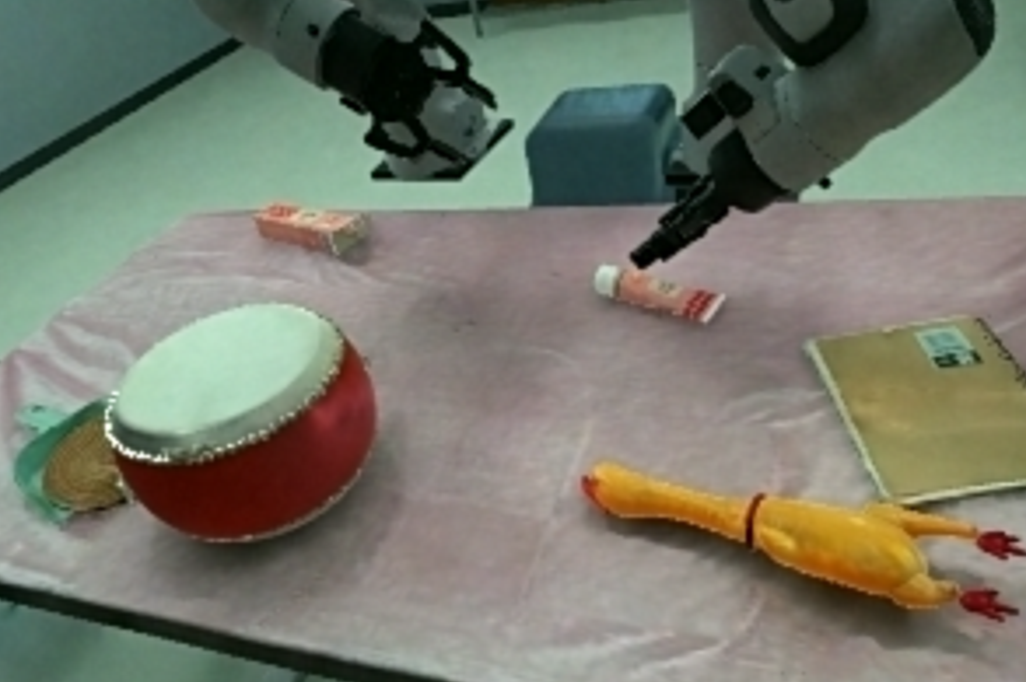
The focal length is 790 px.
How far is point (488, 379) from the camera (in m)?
0.823
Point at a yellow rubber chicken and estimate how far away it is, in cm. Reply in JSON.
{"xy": [852, 536], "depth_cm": 51.9}
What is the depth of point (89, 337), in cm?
107.4
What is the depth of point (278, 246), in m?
1.176
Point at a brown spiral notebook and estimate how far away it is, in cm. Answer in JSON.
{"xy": [894, 410], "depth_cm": 66.2}
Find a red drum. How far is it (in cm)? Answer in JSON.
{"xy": [278, 382], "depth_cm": 65.3}
